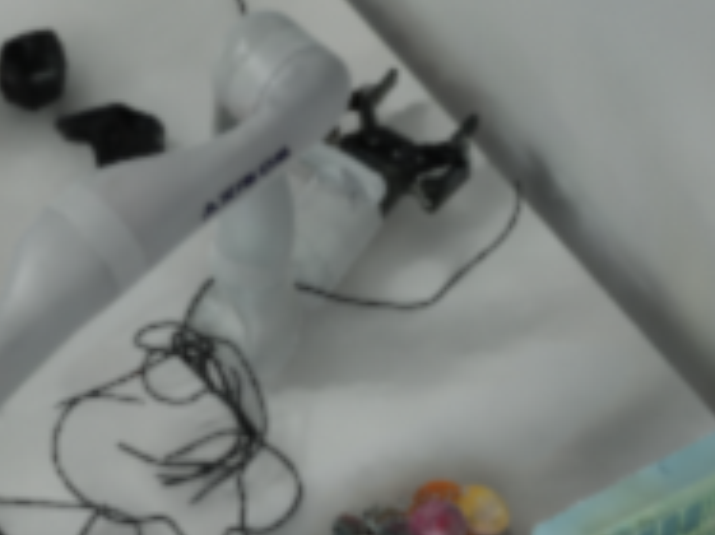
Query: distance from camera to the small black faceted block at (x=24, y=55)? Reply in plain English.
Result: From the lens, the small black faceted block at (x=24, y=55) is about 8.9 ft away.
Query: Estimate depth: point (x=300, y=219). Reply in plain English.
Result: The distance between the lens and point (x=300, y=219) is 8.5 ft.
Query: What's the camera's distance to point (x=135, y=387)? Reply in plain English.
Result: The depth of point (x=135, y=387) is 8.4 ft.
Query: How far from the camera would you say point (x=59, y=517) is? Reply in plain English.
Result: The range from the camera to point (x=59, y=517) is 8.2 ft.
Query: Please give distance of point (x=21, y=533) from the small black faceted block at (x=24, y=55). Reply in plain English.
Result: The 3D distance between point (x=21, y=533) and the small black faceted block at (x=24, y=55) comes to 1.6 ft.
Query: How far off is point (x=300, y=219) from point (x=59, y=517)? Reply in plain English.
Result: The distance from point (x=59, y=517) to point (x=300, y=219) is 1.2 ft.
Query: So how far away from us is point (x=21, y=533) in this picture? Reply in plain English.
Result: The distance from the camera to point (x=21, y=533) comes out to 8.2 ft.
